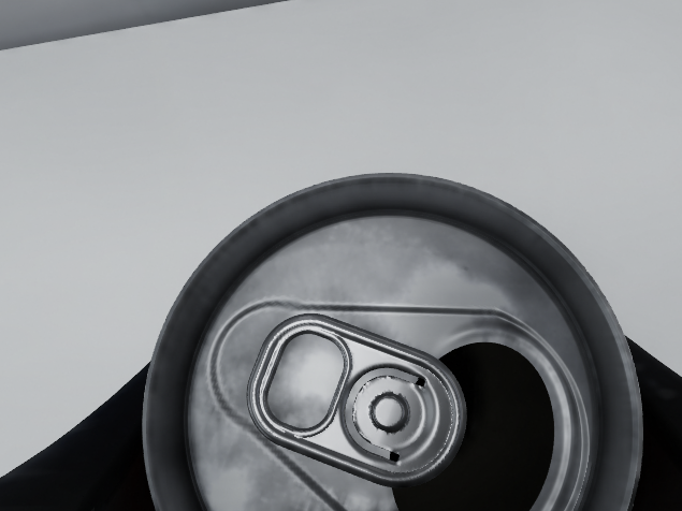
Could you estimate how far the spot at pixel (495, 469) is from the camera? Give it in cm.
15.0 cm.
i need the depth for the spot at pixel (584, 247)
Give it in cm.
26.3 cm.
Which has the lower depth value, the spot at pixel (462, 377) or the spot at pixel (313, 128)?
The spot at pixel (462, 377).
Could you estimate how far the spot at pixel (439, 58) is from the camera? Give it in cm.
28.0 cm.
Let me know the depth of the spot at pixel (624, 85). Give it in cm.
27.3 cm.
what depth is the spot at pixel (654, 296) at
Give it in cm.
25.9 cm.
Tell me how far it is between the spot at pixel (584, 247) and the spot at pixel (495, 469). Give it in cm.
13.5 cm.
